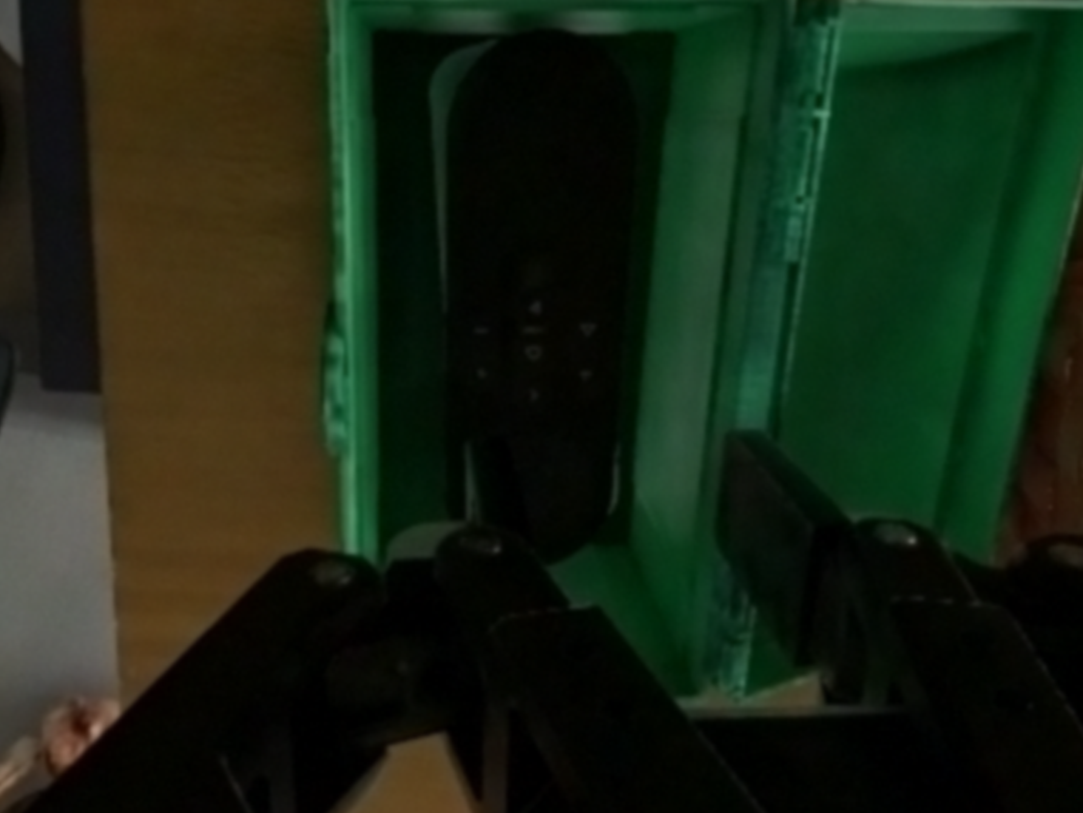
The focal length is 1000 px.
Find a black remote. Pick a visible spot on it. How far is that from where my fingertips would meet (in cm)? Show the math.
Where the fingertips would meet: pixel (611, 482), depth ~ 16.9 cm
Black remote: pixel (524, 274), depth ~ 20.6 cm
Ahead = object depth - fingertip depth = 20.6 - 16.9 = 3.7 cm
Right of the fingertips ~ -1.1 cm
Down from the fingertips ~ -4.0 cm
Straight-line distance = sqrt(ahead**2 + right**2 + down**2) = sqrt(3.7**2 + (-1.1)**2 + (-4.0)**2) = 5.6 cm
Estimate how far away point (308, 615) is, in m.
0.107
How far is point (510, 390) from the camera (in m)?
0.215
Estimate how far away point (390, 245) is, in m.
0.230
